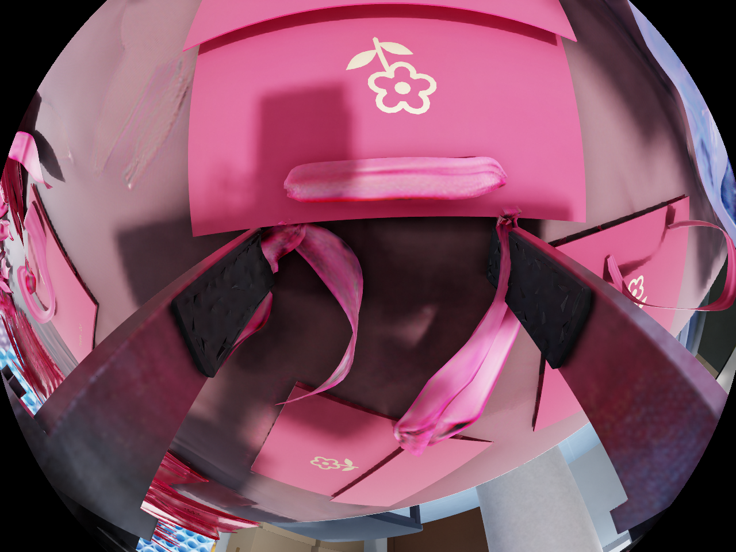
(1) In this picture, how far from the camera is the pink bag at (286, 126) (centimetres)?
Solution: 6.7 cm
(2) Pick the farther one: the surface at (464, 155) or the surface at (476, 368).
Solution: the surface at (476, 368)
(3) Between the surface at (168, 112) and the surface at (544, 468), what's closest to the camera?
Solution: the surface at (168, 112)
